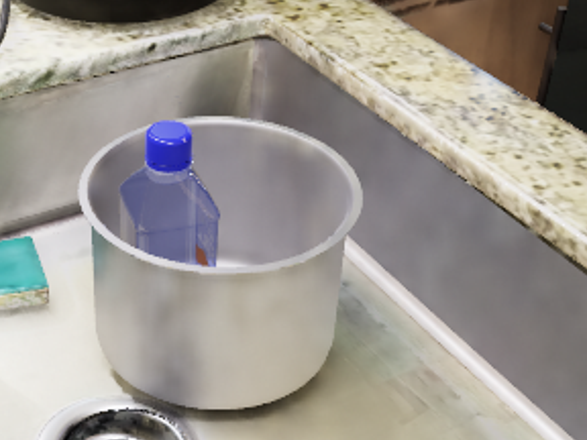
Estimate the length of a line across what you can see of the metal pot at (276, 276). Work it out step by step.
True span ≈ 22.4 cm
Edges: (220, 116), (220, 409)
Apparent span = 409 - 116 = 293 px
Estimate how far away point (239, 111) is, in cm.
102.0
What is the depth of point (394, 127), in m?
0.867
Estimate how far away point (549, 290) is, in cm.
75.4
